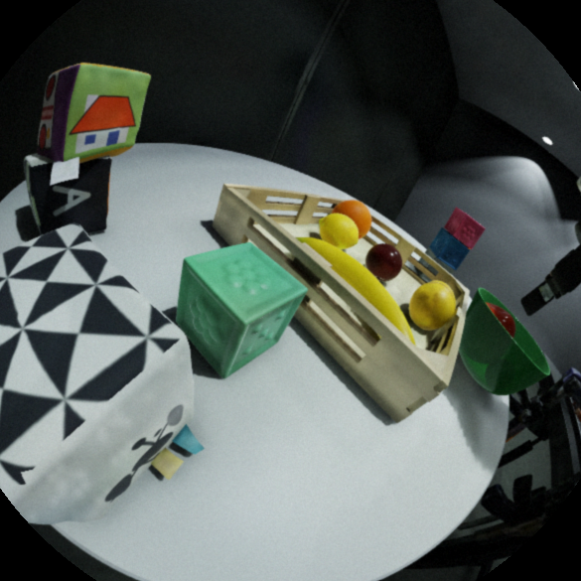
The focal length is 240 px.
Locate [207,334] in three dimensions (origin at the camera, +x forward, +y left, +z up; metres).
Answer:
(0.132, 0.048, -0.025)

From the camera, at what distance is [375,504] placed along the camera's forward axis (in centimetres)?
10.0

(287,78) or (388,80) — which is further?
(388,80)

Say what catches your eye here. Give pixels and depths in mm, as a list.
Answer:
- dark fruit [388, 262]: 287 mm
- pink block [465, 227]: 354 mm
- green bowl [486, 352]: 195 mm
- green block [229, 287]: 123 mm

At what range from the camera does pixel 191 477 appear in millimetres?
86

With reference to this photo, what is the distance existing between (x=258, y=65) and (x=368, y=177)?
1.443 m

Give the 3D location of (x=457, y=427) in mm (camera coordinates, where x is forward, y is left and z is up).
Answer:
(167, -159, -132)

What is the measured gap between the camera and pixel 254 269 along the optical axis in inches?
5.56

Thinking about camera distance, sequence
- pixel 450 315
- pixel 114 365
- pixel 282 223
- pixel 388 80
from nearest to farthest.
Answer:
pixel 114 365 → pixel 450 315 → pixel 282 223 → pixel 388 80

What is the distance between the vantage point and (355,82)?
3.161 ft

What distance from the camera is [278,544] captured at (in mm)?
71

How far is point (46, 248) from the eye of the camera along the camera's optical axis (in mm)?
53

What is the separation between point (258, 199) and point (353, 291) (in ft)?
0.597

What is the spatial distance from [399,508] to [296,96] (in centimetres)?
125.5

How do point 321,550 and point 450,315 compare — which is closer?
point 321,550

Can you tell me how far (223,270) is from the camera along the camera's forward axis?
0.430ft

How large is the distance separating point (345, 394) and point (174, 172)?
1.493 feet

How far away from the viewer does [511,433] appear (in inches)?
10.22
